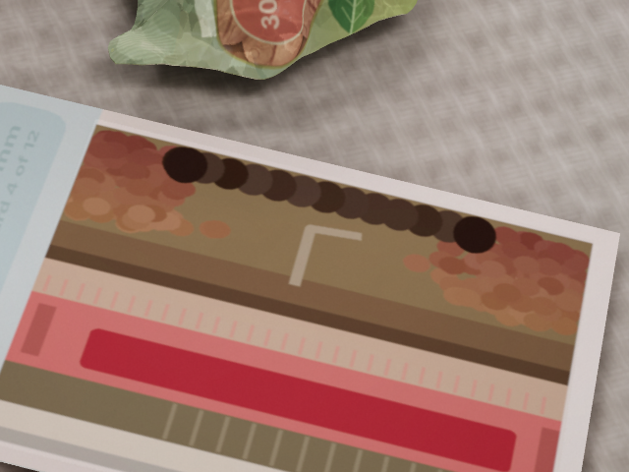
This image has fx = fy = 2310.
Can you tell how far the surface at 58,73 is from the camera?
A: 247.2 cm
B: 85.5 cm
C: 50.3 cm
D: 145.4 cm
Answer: C: 50.3 cm
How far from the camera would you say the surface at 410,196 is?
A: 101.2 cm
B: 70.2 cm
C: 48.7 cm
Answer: C: 48.7 cm
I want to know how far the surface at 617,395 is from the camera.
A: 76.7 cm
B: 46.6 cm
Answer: B: 46.6 cm
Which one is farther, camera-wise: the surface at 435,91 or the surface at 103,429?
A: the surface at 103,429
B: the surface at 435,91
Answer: B: the surface at 435,91
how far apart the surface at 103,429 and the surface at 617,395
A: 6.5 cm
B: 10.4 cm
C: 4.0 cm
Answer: B: 10.4 cm
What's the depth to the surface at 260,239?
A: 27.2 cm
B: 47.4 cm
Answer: B: 47.4 cm
